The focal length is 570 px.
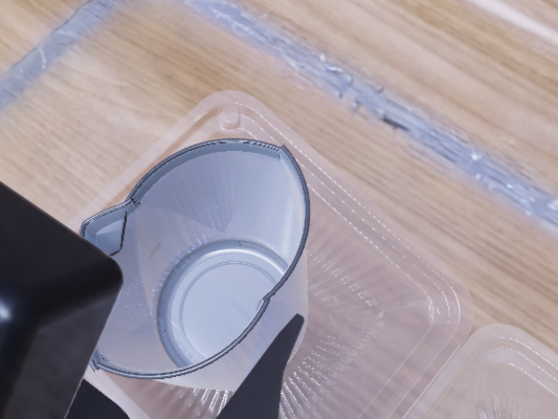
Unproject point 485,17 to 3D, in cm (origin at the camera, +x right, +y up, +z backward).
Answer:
(12.1, 11.2, -33.2)

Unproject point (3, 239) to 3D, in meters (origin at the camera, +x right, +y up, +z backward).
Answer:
(-0.035, -0.004, -0.072)

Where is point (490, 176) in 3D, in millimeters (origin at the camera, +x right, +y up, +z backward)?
(110, 17, -294)

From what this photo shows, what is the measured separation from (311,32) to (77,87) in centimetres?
13.7

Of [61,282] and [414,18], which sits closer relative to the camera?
[61,282]

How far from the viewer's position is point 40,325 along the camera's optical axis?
0.216ft

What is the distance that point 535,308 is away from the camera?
268 mm

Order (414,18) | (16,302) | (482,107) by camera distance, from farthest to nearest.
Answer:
(414,18), (482,107), (16,302)

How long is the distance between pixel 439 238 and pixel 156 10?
0.692 ft

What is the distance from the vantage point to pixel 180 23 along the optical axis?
33.5cm

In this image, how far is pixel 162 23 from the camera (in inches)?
13.22

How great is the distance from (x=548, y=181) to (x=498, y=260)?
0.171 feet

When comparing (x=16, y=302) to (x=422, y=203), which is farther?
(x=422, y=203)

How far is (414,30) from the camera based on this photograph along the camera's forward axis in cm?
32.9

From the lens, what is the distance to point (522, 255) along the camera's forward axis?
278 millimetres

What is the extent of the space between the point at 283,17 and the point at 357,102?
0.072 meters

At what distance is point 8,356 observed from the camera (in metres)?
0.065

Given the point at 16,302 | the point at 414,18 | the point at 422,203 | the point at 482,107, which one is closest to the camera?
the point at 16,302

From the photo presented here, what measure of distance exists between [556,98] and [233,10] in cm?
19.0

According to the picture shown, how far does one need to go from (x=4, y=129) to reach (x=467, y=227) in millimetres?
253

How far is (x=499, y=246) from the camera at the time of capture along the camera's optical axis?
280 millimetres

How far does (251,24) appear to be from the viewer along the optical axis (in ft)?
1.095
